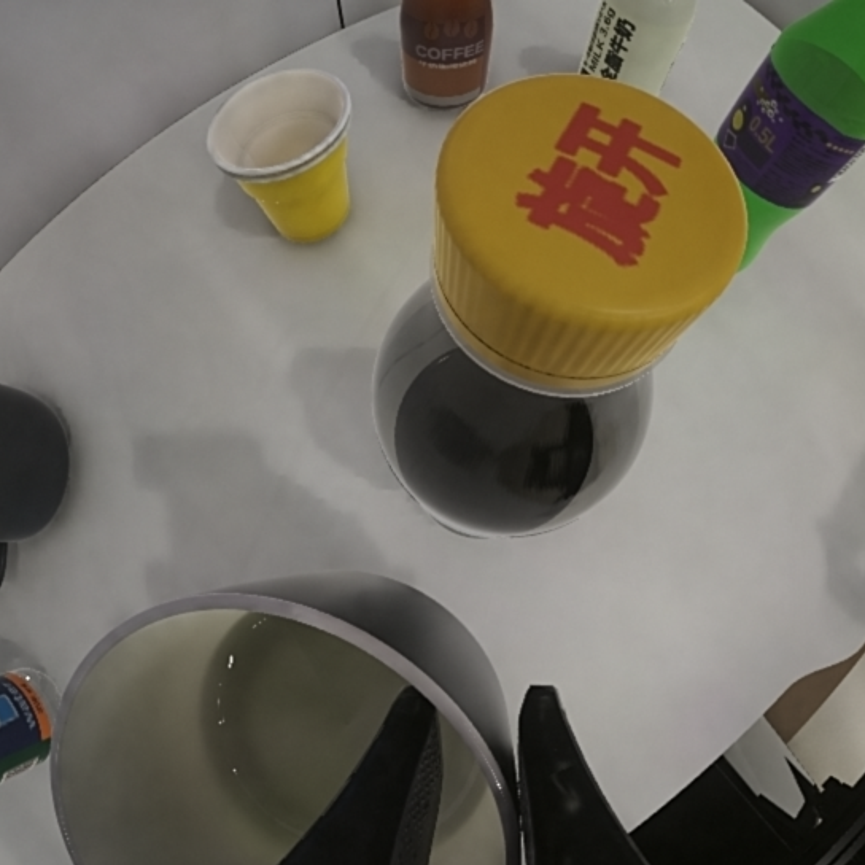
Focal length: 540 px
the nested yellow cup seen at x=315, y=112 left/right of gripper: left
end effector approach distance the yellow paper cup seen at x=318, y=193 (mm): 216
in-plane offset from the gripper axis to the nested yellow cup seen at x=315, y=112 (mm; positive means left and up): (101, 161)
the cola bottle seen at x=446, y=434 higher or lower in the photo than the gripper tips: higher
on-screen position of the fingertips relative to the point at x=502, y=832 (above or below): above
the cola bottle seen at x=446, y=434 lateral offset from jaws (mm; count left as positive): 5
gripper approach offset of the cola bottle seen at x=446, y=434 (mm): 14
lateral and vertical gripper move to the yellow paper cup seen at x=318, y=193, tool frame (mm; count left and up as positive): (94, 111)
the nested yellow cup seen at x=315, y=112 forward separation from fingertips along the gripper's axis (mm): 231
